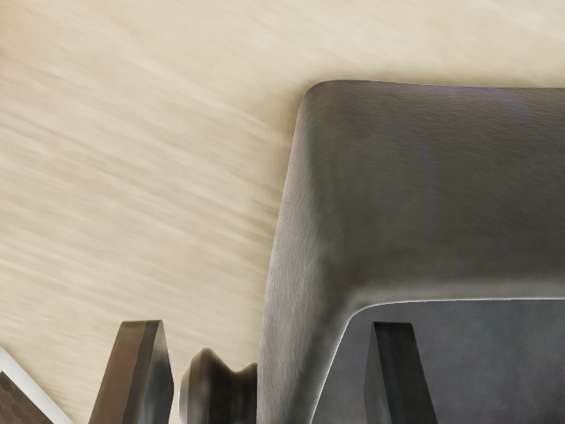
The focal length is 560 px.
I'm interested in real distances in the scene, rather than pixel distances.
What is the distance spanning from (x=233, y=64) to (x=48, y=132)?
1.87 inches

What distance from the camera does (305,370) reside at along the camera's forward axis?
79mm

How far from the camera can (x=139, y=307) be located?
16.4 centimetres

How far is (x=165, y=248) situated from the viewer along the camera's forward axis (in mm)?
151

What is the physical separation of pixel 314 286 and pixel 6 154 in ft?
0.312

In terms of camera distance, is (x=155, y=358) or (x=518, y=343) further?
(x=518, y=343)

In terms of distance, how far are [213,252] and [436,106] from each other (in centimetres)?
7.2

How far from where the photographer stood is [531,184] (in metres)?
0.086

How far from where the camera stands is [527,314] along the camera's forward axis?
0.505 feet

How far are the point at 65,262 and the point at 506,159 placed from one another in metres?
0.118

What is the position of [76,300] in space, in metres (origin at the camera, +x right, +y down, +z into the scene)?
(-0.060, 0.026, 0.162)

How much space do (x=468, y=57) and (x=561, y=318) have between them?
3.17 inches

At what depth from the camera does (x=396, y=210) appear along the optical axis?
0.080m

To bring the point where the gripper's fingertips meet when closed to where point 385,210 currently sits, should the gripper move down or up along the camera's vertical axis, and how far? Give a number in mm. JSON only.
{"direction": "up", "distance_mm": 27}

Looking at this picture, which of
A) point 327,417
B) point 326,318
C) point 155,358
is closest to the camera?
point 326,318

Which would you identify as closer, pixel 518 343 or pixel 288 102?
pixel 288 102

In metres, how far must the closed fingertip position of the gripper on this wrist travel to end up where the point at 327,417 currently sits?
0.084

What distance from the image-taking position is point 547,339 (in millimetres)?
159

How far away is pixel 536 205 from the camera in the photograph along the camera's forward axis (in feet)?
0.266

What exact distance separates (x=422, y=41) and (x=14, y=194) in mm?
106

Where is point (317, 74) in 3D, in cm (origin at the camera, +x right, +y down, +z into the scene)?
(0.8, -3.0, 12.3)

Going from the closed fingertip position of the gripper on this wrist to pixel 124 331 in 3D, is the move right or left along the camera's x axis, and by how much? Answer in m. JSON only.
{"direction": "left", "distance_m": 0.025}

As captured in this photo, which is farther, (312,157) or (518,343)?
(518,343)

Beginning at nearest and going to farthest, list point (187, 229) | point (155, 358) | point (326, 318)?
point (326, 318) < point (155, 358) < point (187, 229)

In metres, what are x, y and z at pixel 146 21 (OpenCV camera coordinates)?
(-0.028, -0.040, 0.117)

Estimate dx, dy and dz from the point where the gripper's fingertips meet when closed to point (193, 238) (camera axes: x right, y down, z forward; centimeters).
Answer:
(-2.1, -1.9, 4.2)

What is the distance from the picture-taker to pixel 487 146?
96 mm
